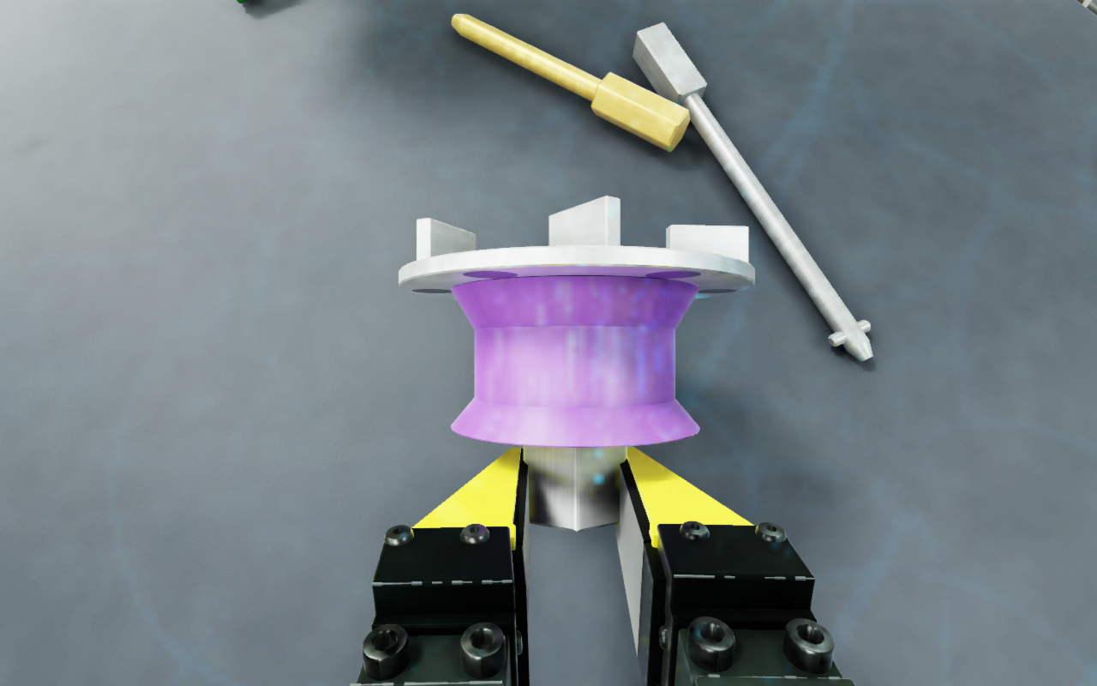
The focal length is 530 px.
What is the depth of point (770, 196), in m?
0.191
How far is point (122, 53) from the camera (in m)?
0.214
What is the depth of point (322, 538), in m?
0.151
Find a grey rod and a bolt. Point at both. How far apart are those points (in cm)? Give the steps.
Grey rod: at (664, 66), depth ≈ 19.5 cm
Bolt: at (670, 125), depth ≈ 18.3 cm
Difference across the image ≈ 2.7 cm
Depth difference = 19.5 - 18.3 = 1.2 cm
Straight-line distance = sqrt(difference across the image^2 + depth difference^2) = sqrt(2.7^2 + 1.2^2) = 3.0 cm
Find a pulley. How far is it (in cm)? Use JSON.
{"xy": [581, 338], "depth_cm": 9.2}
